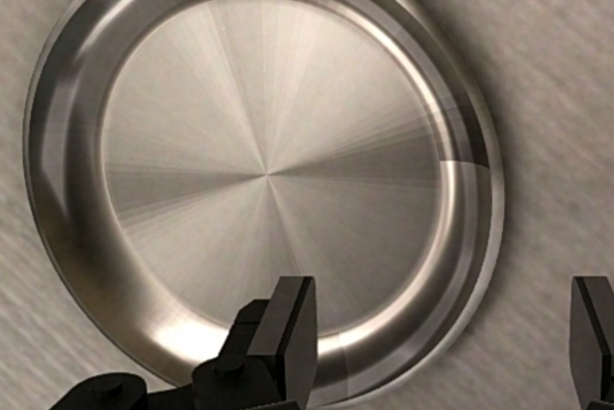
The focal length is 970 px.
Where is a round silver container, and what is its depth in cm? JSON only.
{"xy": [186, 130], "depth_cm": 27.8}
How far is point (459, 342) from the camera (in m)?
0.28
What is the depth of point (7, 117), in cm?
29.1
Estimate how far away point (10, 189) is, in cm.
29.7
